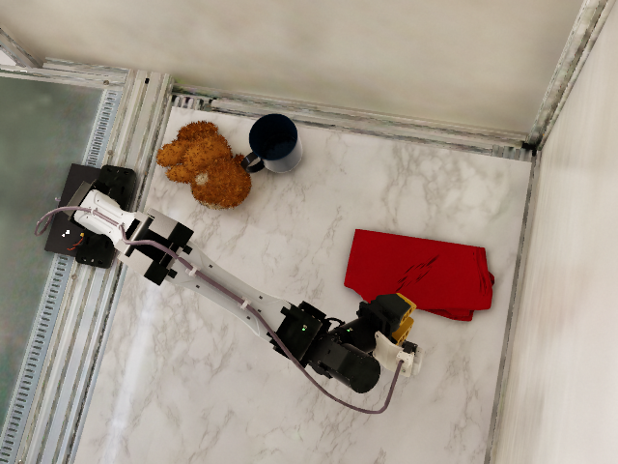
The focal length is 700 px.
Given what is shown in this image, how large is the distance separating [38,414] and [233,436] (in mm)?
377

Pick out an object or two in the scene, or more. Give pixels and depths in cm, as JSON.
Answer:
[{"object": "blue cup", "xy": [266, 146], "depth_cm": 134.6}, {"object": "brown plush toy", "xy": [218, 185], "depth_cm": 125.3}]

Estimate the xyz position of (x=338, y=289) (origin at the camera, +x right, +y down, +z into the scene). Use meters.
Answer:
(0.053, 0.104, 1.265)

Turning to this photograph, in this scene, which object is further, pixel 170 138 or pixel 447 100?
pixel 170 138

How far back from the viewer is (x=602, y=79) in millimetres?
817

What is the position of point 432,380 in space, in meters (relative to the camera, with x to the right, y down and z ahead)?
(0.211, 0.254, 1.203)

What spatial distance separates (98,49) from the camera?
1377 millimetres

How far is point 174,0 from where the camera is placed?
1.119 meters

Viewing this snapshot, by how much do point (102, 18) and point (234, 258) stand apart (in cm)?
48.6

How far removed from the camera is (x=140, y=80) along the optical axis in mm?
1427

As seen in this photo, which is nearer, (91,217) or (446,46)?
(446,46)

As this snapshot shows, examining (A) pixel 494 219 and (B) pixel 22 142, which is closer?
(A) pixel 494 219

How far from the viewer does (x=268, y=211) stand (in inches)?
51.95

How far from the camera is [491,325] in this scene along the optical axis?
1210mm

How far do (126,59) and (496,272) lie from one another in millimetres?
824

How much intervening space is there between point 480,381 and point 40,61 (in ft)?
3.611

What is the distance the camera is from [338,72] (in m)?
1.247

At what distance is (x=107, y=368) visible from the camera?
50.89 inches
